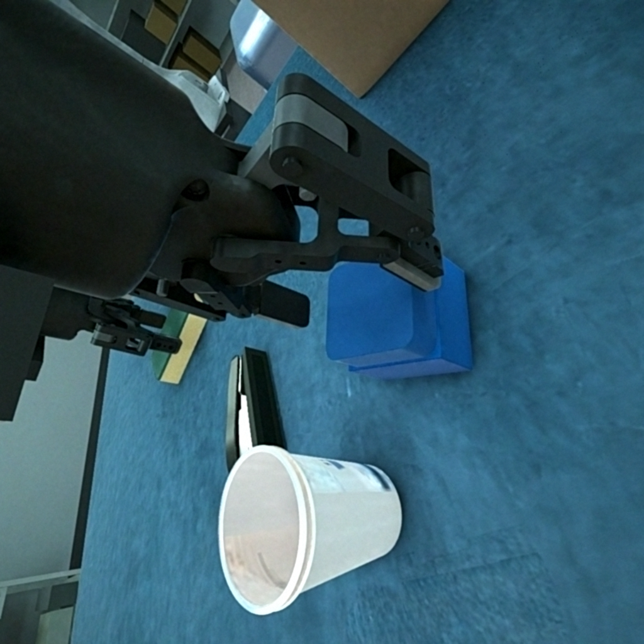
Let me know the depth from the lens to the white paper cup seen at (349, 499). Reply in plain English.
0.190 m.
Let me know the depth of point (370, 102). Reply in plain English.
0.354 m.
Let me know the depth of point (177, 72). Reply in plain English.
0.652 m.
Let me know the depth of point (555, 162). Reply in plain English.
0.208 m.
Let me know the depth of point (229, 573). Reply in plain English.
0.187 m.
